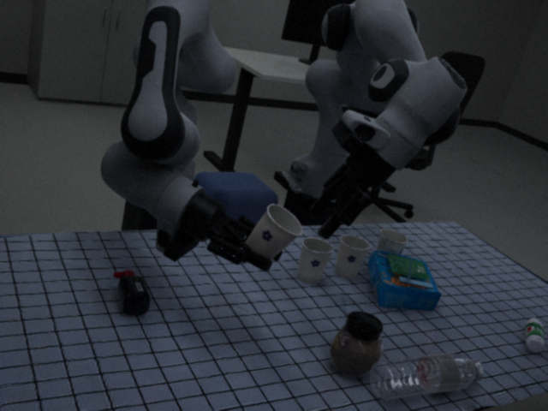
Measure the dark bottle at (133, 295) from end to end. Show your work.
Real size ≈ 7.6 cm
Endpoints: (127, 275), (140, 315)
Apparent size = √((140 - 127)² + (315 - 275)²) = 42 px
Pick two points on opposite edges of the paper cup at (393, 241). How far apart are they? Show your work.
Real size ≈ 6.7 cm
Endpoints: (378, 239), (405, 243)
Apparent size = √((405 - 378)² + (243 - 239)²) = 27 px
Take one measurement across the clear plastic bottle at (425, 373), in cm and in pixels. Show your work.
Real size ≈ 6.2 cm
Endpoints: (424, 356), (428, 393)
Apparent size = √((428 - 424)² + (393 - 356)²) = 37 px
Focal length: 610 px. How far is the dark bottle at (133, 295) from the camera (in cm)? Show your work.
Distance from the camera = focal length · real size / apparent size = 610 · 7.6 / 42 = 110.4 cm
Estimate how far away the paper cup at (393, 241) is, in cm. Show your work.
Distance from the camera = focal length · real size / apparent size = 610 · 6.7 / 27 = 151.4 cm
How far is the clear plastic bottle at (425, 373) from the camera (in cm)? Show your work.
Distance from the camera = focal length · real size / apparent size = 610 · 6.2 / 37 = 102.2 cm
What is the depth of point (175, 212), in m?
1.013
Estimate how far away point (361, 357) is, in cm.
102.8
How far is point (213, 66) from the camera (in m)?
1.400
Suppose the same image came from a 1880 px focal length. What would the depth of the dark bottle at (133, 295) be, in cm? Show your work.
Distance from the camera = focal length · real size / apparent size = 1880 · 7.6 / 42 = 340.2 cm
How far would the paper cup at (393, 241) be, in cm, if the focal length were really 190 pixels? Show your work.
Distance from the camera = focal length · real size / apparent size = 190 · 6.7 / 27 = 47.1 cm
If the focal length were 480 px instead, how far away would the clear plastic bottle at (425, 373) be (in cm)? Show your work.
Distance from the camera = focal length · real size / apparent size = 480 · 6.2 / 37 = 80.4 cm
